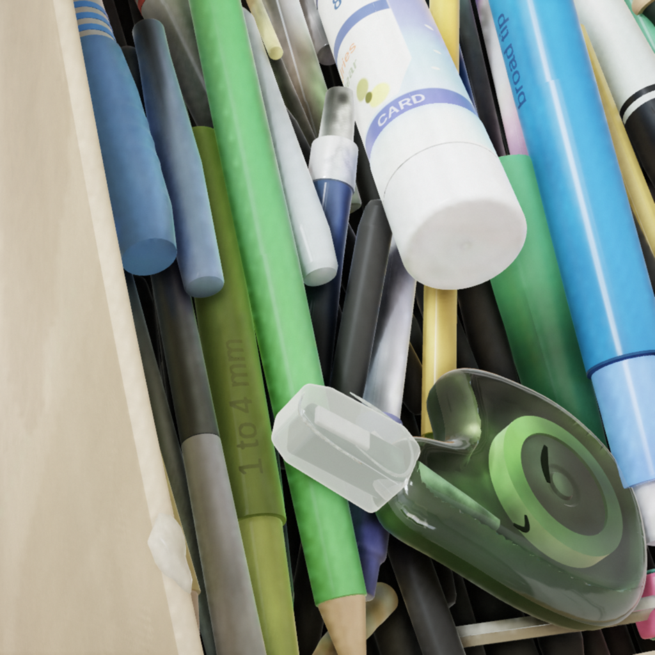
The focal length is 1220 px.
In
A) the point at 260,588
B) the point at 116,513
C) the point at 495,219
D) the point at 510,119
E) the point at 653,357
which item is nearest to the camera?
the point at 116,513

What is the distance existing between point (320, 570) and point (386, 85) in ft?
0.317

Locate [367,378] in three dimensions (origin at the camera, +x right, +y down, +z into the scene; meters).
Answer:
(0.008, 0.010, 0.230)

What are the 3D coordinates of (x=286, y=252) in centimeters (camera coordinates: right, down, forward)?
(-0.7, -1.4, 22.1)

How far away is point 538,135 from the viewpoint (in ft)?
0.854

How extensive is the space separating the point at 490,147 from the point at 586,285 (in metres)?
0.039

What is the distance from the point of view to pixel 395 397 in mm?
226

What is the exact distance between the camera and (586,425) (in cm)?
24.9

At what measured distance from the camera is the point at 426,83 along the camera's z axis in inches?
9.29

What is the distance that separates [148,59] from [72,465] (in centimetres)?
10.0

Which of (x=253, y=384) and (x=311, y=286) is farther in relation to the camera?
(x=311, y=286)

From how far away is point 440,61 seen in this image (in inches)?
9.59

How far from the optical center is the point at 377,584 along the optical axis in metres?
0.221

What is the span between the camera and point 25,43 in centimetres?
18.5

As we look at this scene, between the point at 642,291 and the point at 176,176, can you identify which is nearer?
the point at 176,176

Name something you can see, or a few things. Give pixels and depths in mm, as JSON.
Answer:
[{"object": "glue stick", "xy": [426, 104], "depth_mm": 231}, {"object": "green pencil", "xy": [259, 215], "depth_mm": 223}, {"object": "grey pen", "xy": [217, 492], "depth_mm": 193}, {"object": "correction tape dispenser", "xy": [499, 519], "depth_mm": 206}]

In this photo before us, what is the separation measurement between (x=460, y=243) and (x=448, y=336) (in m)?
0.027

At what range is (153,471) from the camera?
139 mm
